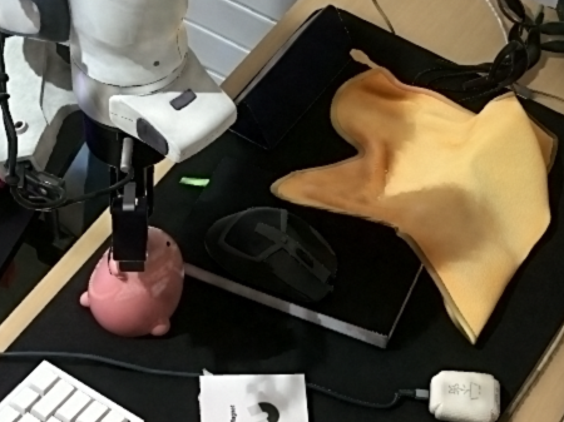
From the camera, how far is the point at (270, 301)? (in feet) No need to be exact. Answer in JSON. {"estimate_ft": 5}
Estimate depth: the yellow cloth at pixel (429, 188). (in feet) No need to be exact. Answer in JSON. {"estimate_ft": 5}
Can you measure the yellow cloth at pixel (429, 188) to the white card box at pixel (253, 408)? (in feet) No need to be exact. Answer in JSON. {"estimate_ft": 1}
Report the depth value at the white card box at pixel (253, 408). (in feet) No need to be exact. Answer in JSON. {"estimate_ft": 4}
